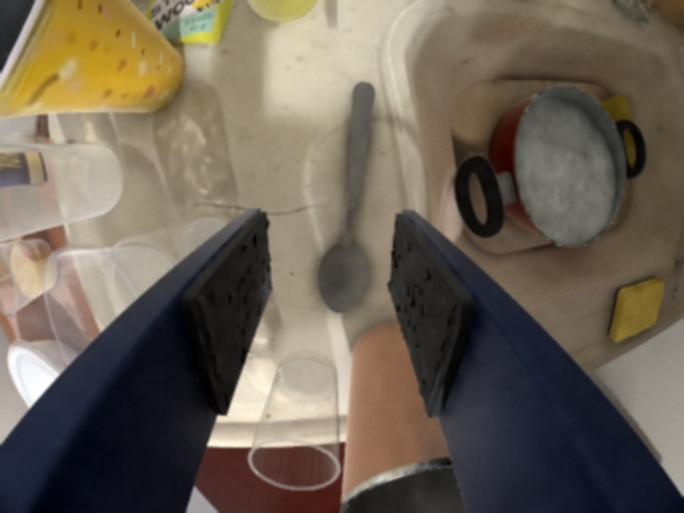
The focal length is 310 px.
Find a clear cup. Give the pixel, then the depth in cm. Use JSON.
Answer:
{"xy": [301, 388], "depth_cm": 22.2}

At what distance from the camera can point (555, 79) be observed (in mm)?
289

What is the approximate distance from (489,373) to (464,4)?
30.4 cm

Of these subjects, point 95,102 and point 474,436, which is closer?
point 474,436

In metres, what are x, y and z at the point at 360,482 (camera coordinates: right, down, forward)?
(0.009, 0.109, 0.119)

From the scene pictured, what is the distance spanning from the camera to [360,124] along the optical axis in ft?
0.712

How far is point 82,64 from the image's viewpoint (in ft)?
0.304

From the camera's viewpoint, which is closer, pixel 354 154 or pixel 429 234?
pixel 429 234

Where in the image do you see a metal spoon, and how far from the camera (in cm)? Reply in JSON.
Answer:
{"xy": [348, 287], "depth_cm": 25.7}

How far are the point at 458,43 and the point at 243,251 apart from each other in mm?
315

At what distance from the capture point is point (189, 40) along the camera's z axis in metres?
0.196

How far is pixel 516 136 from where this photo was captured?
0.822 feet

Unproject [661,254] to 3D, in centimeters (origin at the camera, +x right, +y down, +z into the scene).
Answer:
(49.1, -0.3, 28.3)

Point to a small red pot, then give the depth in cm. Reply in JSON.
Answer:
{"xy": [531, 160], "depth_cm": 27.7}

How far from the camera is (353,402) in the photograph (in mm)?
192

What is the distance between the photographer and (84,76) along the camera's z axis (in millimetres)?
101

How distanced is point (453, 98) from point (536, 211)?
15.8 cm

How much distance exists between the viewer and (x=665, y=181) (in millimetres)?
272

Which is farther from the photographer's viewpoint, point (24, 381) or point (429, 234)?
point (24, 381)

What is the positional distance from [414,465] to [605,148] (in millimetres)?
413
